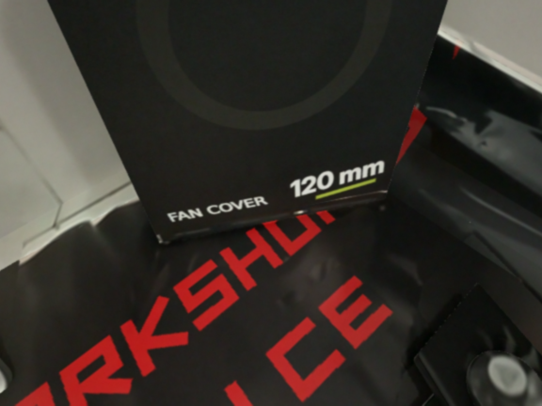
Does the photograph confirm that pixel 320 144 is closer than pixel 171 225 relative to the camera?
Yes

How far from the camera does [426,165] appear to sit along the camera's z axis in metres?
0.413

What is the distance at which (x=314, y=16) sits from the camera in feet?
0.779

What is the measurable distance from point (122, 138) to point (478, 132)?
33.1cm

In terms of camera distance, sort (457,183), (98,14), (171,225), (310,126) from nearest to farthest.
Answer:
1. (98,14)
2. (310,126)
3. (171,225)
4. (457,183)

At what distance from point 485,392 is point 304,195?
0.209m

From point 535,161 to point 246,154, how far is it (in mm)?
271

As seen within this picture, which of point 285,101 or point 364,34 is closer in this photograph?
point 364,34

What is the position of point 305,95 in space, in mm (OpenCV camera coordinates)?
(25, -79, 281)

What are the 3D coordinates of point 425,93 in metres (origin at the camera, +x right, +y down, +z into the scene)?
(0.164, -0.116, 0.406)

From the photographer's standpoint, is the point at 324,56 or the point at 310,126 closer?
the point at 324,56

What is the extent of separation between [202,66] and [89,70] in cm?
6.7

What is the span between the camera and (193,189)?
1.084ft

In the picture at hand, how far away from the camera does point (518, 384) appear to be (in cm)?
24.8

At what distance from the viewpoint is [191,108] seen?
26.9 centimetres

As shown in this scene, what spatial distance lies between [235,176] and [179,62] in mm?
113

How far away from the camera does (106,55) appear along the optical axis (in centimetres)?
22.8

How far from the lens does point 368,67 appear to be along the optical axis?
0.275 m

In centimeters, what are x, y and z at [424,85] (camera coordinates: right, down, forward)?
(16.3, -12.4, 40.4)

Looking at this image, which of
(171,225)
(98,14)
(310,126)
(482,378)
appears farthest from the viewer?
(171,225)

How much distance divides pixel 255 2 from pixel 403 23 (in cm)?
10.2

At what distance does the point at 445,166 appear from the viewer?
40.3cm

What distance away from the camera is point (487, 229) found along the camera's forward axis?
1.225 ft
